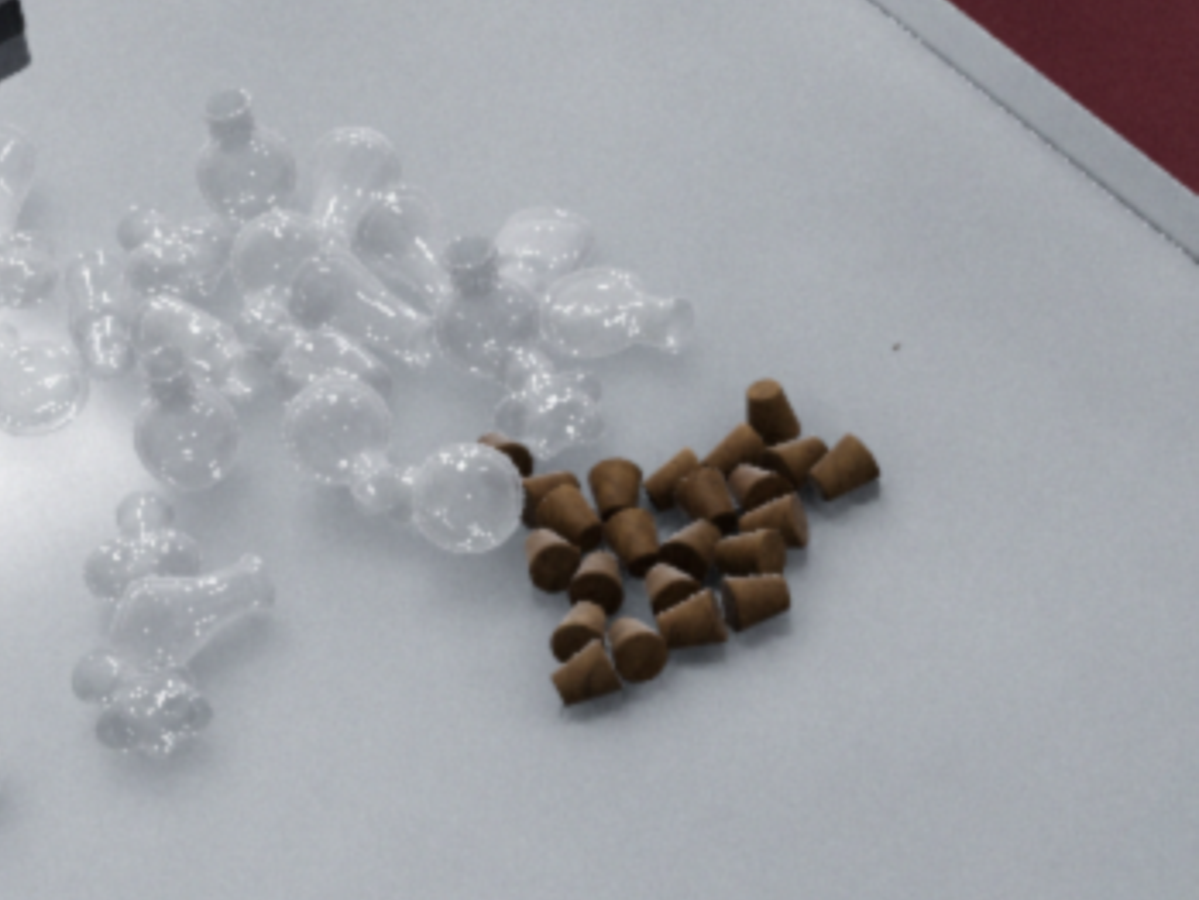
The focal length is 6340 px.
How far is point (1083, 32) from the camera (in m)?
2.420
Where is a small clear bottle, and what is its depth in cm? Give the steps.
Pixel: (355, 413)
Endpoints: (285, 446), (391, 446)
Size in pixels = 391 − 285 = 106 px
Actual size ≈ 1.8 cm
Depth = focal length × actual size / size in pixels = 6340 × 1.8 / 106 = 107.7 cm
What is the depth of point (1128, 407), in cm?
103.8
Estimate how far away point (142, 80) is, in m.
1.187
